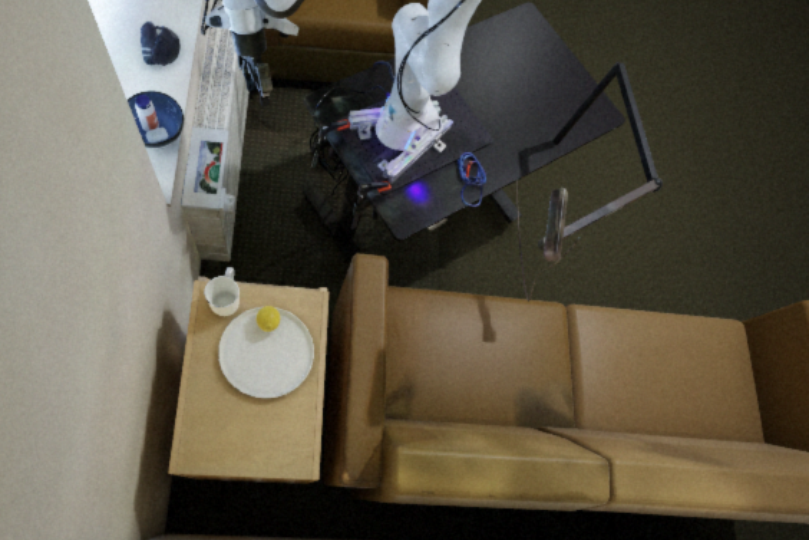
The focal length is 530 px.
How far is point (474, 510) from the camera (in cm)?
221.4
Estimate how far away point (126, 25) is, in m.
1.71
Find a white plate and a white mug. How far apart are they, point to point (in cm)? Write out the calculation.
White plate: at (281, 369), depth ~ 149.5 cm
White mug: at (224, 299), depth ~ 153.1 cm
Gap across the image ~ 26.3 cm
Depth gap = 153.1 - 149.5 = 3.6 cm
Straight-line distance = sqrt(gap across the image**2 + depth gap**2) = sqrt(26.3**2 + 3.6**2) = 26.5 cm
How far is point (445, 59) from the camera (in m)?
1.32
